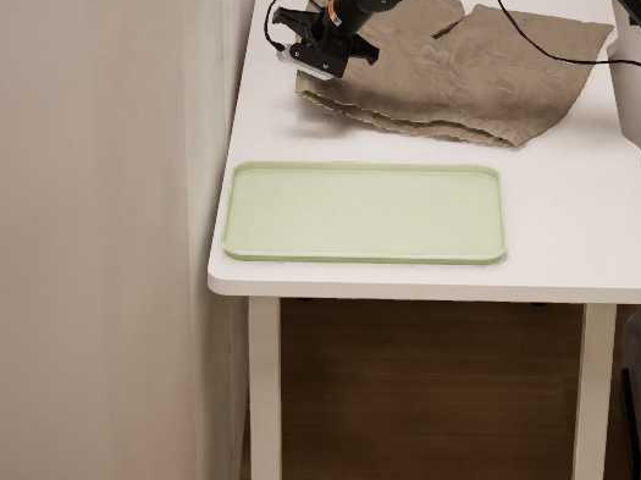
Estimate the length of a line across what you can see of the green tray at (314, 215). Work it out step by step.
Actual size ≈ 37.9 cm
Edge pixels: (226, 210), (504, 215)
Apparent size = √((504 − 226)² + (215 − 210)²) = 278 px
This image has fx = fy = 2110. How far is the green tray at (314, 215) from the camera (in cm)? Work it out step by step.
Distance from the camera = focal length × actual size ÷ apparent size = 2110 × 37.9 ÷ 278 = 287.7 cm
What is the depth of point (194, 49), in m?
2.655
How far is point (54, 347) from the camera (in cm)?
219.5
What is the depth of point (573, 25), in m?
3.440
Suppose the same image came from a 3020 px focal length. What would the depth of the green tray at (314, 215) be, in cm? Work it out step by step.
Distance from the camera = focal length × actual size ÷ apparent size = 3020 × 37.9 ÷ 278 = 411.7 cm
